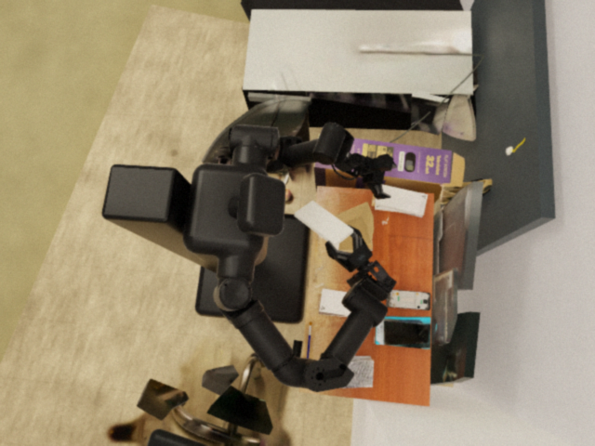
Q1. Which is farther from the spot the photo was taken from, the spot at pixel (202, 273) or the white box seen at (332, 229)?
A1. the spot at pixel (202, 273)

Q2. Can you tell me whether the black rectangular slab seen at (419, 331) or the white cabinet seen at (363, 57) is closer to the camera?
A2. the black rectangular slab

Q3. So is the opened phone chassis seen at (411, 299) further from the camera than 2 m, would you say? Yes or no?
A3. no

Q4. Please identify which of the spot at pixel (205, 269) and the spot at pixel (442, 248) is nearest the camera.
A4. the spot at pixel (442, 248)

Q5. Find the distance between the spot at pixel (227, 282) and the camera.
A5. 1.09 m

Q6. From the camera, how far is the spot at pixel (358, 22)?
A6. 1.95 m

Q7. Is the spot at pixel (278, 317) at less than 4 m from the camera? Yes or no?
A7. yes

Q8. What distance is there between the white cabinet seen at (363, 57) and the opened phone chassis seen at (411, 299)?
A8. 1.08 m

